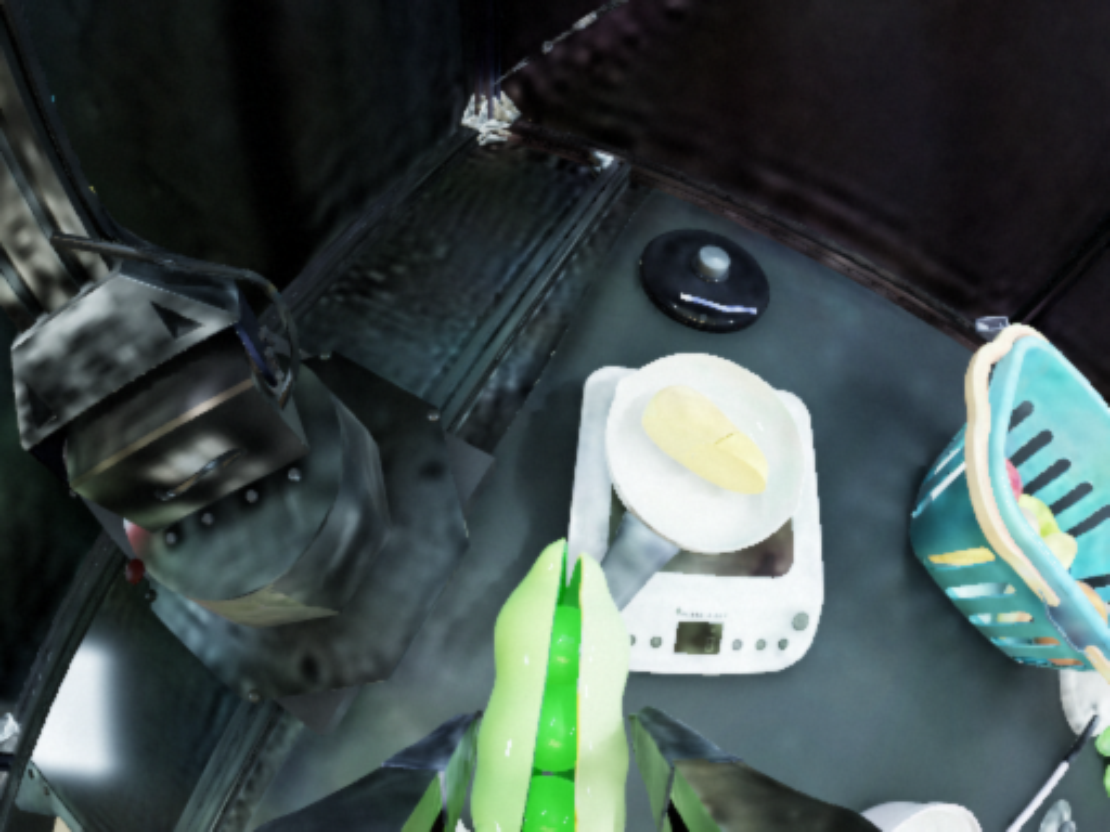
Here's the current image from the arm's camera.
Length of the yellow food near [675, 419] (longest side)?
about 3.0 in
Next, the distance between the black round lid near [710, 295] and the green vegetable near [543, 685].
about 13.7 in
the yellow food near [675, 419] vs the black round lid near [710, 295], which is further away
the black round lid
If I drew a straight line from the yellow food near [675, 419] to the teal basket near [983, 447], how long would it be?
about 6.9 in
